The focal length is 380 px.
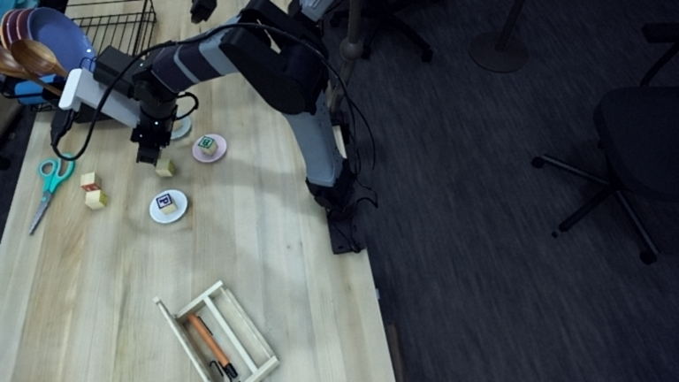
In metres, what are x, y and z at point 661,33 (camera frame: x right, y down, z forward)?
(1.100, -0.539, 1.295)

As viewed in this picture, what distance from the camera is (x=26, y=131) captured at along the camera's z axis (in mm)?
2040

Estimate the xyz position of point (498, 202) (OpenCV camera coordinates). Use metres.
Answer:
(0.740, 0.056, 1.769)

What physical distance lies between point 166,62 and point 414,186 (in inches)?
56.20

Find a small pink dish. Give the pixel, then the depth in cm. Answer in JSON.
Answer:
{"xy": [203, 156], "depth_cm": 89.7}

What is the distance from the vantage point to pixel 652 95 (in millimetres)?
1442

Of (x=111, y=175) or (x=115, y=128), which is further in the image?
(x=115, y=128)

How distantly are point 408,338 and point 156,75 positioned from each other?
131.1 cm

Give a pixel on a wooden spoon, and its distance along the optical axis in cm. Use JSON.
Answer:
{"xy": [20, 49], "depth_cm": 79.1}

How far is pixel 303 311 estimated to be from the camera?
722mm

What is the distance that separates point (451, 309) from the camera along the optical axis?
5.053ft

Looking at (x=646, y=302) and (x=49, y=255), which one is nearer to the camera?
(x=49, y=255)

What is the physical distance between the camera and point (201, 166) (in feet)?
2.910

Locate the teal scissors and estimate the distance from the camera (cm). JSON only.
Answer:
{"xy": [51, 180], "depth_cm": 86.5}

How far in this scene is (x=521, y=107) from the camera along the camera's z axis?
2044 mm

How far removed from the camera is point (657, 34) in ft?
4.236

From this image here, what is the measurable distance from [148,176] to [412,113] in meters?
1.480

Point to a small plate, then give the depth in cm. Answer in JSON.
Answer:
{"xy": [179, 197], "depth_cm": 84.1}

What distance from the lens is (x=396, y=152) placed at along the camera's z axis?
1920 millimetres

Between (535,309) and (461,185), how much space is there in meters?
0.617

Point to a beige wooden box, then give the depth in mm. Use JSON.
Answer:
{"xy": [222, 311], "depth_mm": 714}

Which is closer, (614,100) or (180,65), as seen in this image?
(180,65)
